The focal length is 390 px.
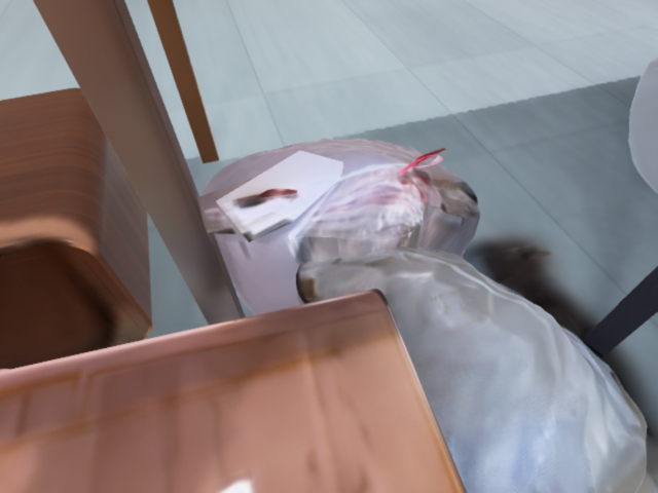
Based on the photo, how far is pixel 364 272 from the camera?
0.462 metres

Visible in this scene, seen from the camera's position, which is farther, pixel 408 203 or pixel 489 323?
pixel 408 203

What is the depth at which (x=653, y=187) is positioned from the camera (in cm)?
99.3

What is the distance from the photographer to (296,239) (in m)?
0.471

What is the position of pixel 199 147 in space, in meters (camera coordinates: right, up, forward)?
(-0.363, 0.279, 1.089)

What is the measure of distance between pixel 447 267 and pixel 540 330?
0.405ft

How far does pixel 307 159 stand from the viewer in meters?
0.517

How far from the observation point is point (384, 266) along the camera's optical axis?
1.493 ft

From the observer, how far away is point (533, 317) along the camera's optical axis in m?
0.447

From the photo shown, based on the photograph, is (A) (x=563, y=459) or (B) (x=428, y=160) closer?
(A) (x=563, y=459)

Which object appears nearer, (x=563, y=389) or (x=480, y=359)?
(x=480, y=359)

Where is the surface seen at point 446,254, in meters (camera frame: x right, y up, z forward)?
(0.162, -0.011, 0.534)

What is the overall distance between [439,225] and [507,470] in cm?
31.2

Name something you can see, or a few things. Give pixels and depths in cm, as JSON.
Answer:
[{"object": "full plastic bag", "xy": [366, 177], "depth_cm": 48.3}]

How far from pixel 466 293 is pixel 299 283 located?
0.651ft

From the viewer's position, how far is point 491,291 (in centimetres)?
45.3

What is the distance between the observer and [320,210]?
480 millimetres

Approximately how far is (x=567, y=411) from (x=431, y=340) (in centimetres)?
19.2
